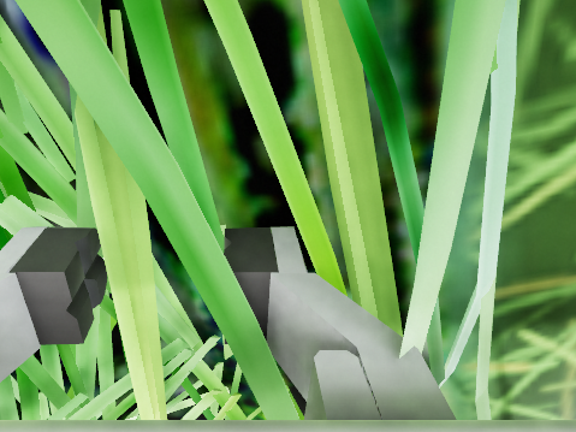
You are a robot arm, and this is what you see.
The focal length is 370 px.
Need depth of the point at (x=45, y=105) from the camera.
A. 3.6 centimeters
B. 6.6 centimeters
B

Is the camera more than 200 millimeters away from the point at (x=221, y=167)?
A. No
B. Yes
A

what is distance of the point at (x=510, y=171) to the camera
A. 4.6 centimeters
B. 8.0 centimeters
B

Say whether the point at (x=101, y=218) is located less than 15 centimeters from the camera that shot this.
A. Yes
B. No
A

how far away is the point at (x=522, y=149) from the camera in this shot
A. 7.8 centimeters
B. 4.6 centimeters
A

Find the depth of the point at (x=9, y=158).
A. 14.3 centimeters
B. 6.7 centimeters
B

